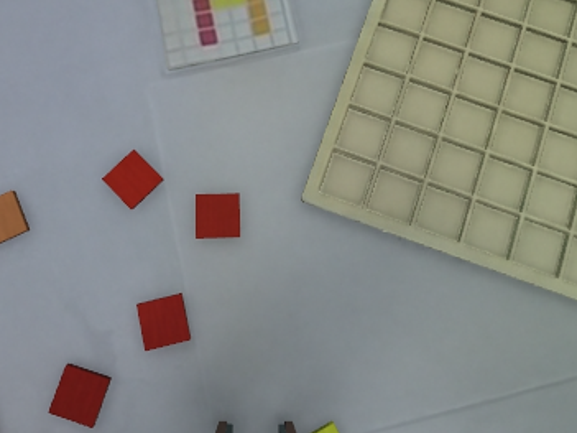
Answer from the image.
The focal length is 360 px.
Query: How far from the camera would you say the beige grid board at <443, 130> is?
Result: roughly 22.2 cm
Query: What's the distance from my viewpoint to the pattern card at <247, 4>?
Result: roughly 21.4 cm
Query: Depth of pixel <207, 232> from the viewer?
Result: roughly 20.4 cm
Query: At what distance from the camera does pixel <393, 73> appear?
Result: roughly 22.0 cm
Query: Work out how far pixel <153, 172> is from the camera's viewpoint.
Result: roughly 20.2 cm
